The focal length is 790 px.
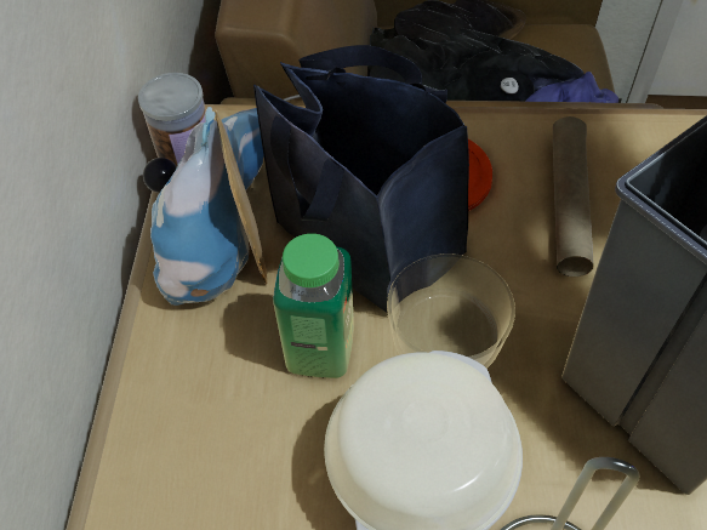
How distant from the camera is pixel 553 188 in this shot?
1127 mm

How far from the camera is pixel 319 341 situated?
34.82 inches

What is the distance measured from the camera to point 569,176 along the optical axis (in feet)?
3.543

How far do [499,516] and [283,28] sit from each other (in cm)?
82.2

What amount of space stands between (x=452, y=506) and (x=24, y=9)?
2.073 ft

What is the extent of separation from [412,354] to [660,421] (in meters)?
0.268

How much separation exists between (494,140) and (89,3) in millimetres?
588

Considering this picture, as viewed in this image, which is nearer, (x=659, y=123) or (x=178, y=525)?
(x=178, y=525)

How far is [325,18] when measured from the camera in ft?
4.598

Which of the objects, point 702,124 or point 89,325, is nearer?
point 702,124

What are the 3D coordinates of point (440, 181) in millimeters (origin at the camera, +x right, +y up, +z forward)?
(101, 97, 916)

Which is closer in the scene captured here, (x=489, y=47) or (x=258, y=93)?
(x=258, y=93)

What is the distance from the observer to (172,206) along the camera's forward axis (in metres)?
0.918

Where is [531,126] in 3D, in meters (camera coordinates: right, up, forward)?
(0.270, 0.209, 1.199)

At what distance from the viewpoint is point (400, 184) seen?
0.873 metres

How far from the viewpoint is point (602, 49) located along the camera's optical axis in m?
1.824

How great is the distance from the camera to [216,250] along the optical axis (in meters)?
0.947
